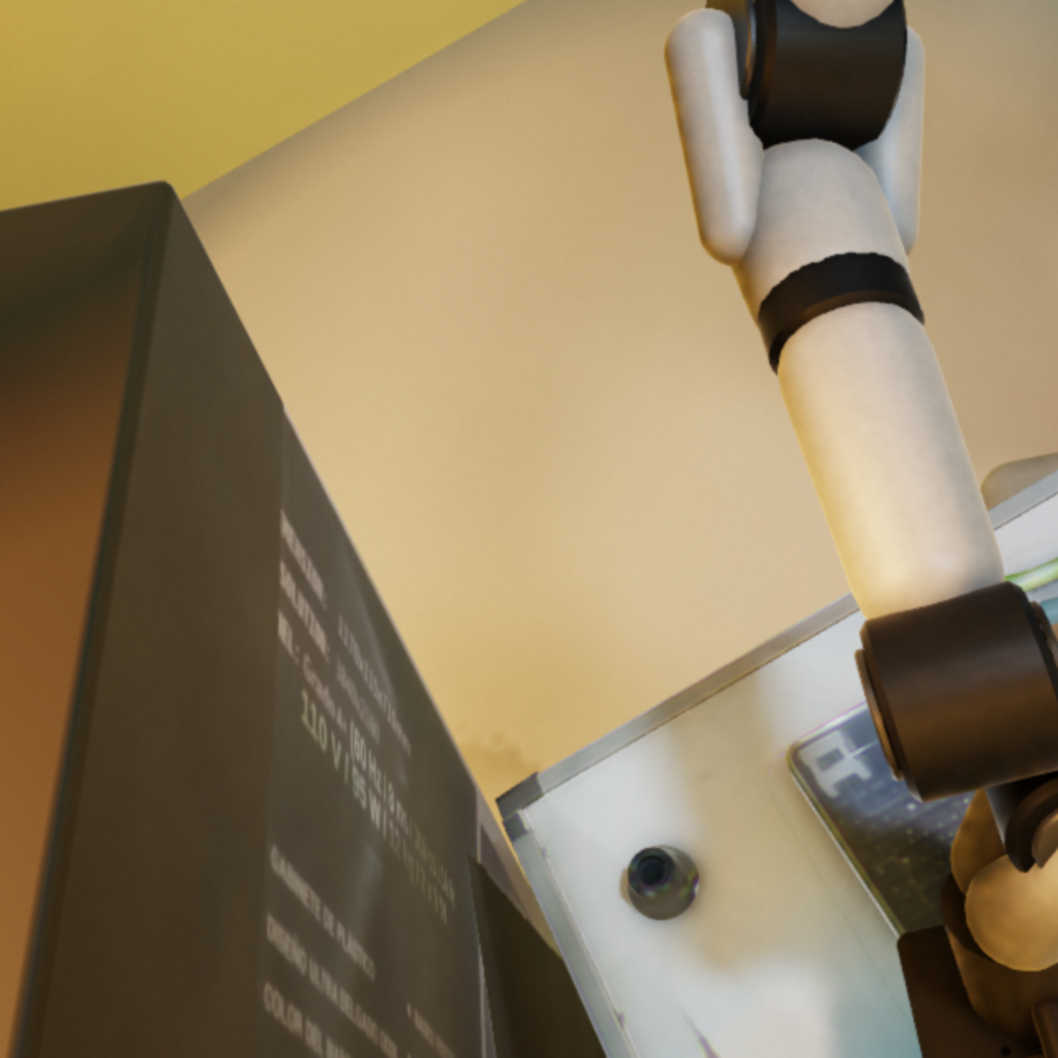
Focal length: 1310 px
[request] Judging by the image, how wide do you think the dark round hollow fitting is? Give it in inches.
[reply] 1.5 in.
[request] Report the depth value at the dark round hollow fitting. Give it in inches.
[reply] 26.8 in.
